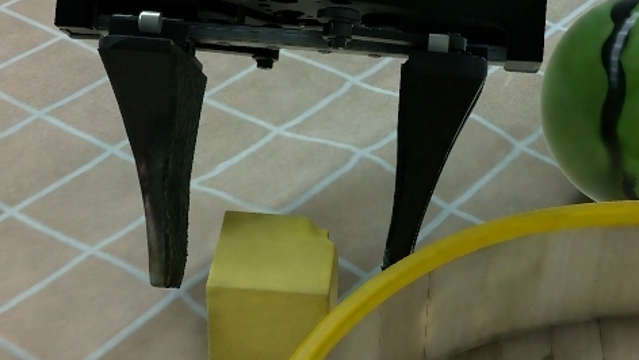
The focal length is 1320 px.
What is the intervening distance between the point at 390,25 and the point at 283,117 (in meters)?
0.129

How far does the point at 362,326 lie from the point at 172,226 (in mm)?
86

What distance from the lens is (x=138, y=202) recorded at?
0.457 metres

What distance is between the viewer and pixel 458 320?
35.1 centimetres

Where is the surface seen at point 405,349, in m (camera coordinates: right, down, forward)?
(0.022, 0.044, 0.343)

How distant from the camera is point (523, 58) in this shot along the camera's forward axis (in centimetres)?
38.1

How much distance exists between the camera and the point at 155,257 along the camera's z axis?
38.0cm

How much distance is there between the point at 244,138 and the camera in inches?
19.36

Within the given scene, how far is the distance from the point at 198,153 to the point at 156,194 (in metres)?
0.105

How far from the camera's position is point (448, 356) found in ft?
1.170

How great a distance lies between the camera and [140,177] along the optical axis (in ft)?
1.246

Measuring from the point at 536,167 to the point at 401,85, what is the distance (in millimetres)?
128

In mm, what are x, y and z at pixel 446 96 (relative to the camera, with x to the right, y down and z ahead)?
(35, -23, 367)

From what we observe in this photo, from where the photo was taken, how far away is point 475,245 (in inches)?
13.23

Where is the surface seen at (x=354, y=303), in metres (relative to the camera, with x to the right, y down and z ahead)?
(0.008, 0.029, 0.313)

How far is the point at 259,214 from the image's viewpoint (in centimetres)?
39.5
